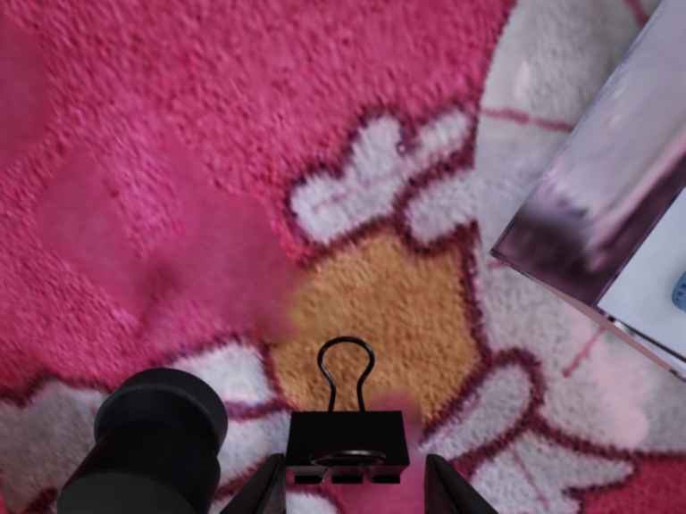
The point at column 496, row 250 is at a depth of 7.9 cm.
In this image, the depth of the black binder clip at column 328, row 455 is roughly 6.2 cm.
In this photo, of the point at column 492, row 509 and the point at column 138, row 393, the one closer to the camera is the point at column 492, row 509.
As the crow flies, the point at column 544, row 192 to the black binder clip at column 328, row 455 is 6.9 cm.
The distance from the camera to the point at column 660, row 319 is 8.3 cm.
Looking through the camera, the point at column 544, row 192 is about 7.3 cm away.
The camera is separated from the point at column 390, row 436 by 8.4 cm.
The depth of the point at column 683, row 193 is 7.6 cm.
